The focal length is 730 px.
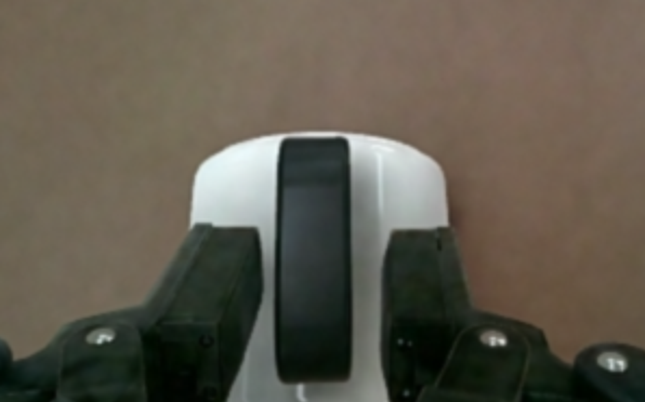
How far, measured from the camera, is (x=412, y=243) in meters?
0.168

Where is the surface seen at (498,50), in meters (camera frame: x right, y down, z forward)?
(0.075, -0.064, 0.301)

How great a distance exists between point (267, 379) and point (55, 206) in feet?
0.476

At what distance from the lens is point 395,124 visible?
0.298m

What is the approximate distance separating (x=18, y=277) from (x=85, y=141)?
2.28 inches

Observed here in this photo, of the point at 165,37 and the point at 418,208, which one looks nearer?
the point at 418,208

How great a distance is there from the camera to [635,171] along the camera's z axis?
0.946 ft

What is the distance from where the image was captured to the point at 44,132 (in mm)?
306

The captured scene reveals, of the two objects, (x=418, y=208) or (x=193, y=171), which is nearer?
(x=418, y=208)

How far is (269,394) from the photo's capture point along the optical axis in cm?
19.5

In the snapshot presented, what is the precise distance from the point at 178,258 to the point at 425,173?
0.296 feet

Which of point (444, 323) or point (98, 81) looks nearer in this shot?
point (444, 323)

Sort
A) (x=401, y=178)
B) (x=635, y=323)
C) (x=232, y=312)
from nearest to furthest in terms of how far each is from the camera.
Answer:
1. (x=232, y=312)
2. (x=401, y=178)
3. (x=635, y=323)

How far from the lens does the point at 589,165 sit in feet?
0.951

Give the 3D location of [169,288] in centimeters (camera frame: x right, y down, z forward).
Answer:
(-3.0, 1.7, 14.9)

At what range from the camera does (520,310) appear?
0.281 meters

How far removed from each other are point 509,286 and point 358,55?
0.114m

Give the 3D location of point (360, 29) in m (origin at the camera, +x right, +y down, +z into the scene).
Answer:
(0.016, -0.073, 0.307)

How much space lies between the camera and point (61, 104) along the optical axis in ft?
1.010

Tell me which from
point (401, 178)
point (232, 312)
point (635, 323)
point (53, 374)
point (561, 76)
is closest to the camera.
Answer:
point (53, 374)

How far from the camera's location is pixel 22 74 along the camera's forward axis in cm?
31.1

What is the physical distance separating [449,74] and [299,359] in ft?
0.563
